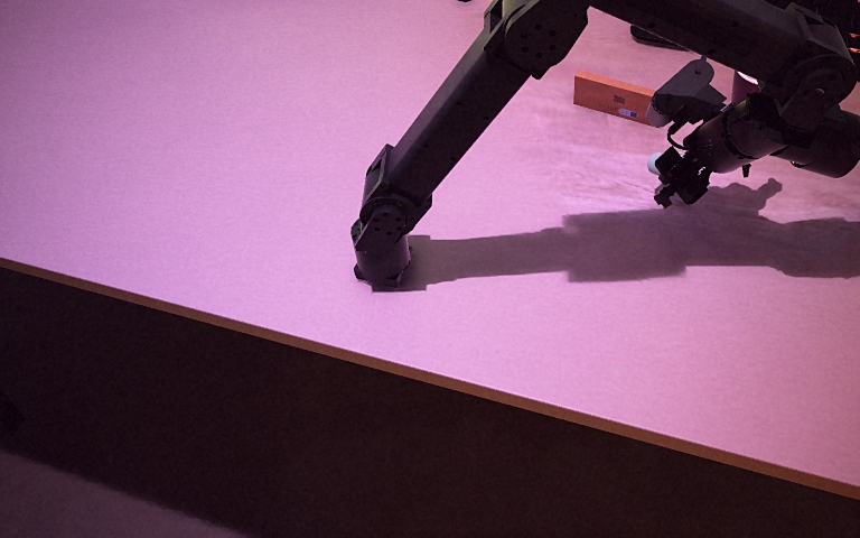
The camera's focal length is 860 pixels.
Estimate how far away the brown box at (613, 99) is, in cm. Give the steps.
Physical size ≈ 4.9 cm
Endpoints: (610, 114), (619, 80)
Size in the image = √((619 − 610)² + (114 − 80)²) = 35 px
Distance from the camera = focal length × physical size ÷ size in the image = 860 × 4.9 ÷ 35 = 120.4 cm
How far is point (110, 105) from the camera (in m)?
1.26
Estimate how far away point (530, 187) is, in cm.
106.8
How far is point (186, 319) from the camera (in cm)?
195.1
